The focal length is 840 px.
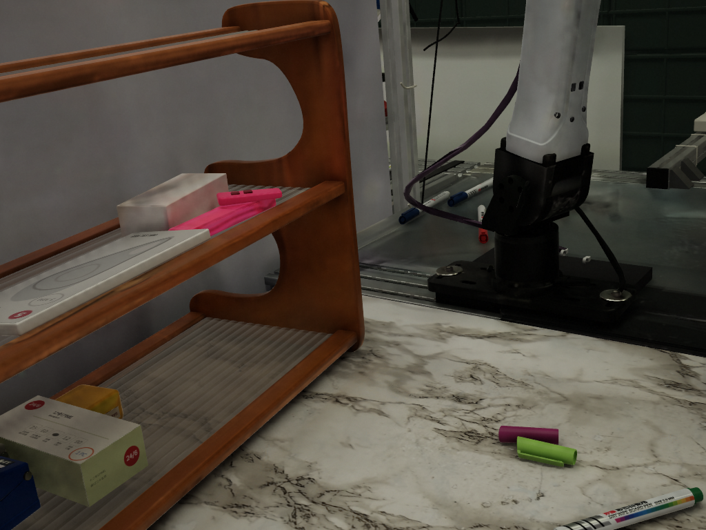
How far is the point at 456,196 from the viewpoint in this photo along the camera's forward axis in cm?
121.3

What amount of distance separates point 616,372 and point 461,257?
0.325m

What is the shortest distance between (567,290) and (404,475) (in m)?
0.319

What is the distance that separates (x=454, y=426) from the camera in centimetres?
64.0

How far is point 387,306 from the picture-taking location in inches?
34.52

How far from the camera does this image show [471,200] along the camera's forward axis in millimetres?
1230

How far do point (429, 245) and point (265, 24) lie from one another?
423 mm

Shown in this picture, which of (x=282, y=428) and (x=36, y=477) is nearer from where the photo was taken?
(x=36, y=477)

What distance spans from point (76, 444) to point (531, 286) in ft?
1.479

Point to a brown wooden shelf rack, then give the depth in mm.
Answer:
(224, 399), 673 mm

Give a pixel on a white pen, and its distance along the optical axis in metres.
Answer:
[648, 509], 0.511 metres

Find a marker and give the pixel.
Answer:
[481, 186]

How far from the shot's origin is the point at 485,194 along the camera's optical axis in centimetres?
125.3

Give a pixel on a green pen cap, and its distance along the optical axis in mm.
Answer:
(525, 448), 587 mm

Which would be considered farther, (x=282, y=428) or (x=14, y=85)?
(x=282, y=428)

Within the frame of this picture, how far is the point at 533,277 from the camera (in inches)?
32.05

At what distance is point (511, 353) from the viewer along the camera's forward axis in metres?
0.749

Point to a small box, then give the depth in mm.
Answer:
(63, 452), 552 mm

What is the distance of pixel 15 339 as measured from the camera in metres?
0.444

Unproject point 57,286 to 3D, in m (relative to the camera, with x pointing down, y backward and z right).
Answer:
(0.013, -0.505, -0.177)

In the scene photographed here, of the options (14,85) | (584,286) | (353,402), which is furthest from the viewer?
(584,286)

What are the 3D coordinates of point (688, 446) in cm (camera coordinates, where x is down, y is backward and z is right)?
(12.7, -58.8, 23.4)
